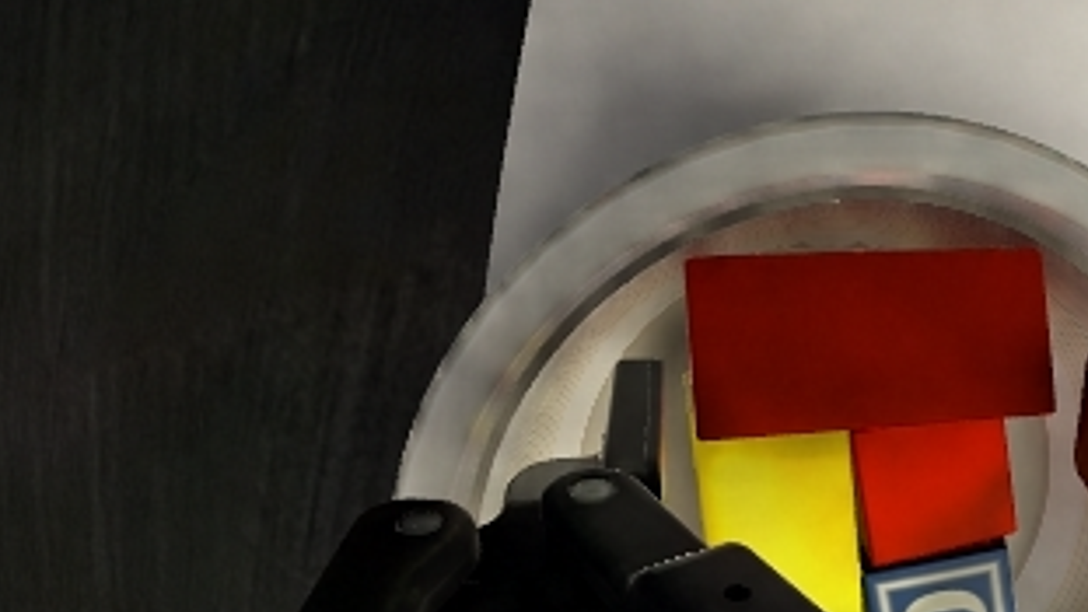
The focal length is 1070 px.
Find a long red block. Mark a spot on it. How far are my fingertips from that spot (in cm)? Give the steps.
Where the fingertips would meet: at (872, 391), depth ≈ 16.9 cm
Long red block: at (743, 375), depth ≈ 16.3 cm
Forward = object depth - fingertip depth = 16.3 - 16.9 = -0.6 cm
Right of the fingertips ≈ -2.1 cm
Down from the fingertips ≈ -0.2 cm
Distance = √(forward² + right² + down²) = √((-0.6)² + (-2.1)² + (-0.2)²) = 2.2 cm
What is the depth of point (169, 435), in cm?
101.7
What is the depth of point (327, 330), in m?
0.997
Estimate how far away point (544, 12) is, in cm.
20.3
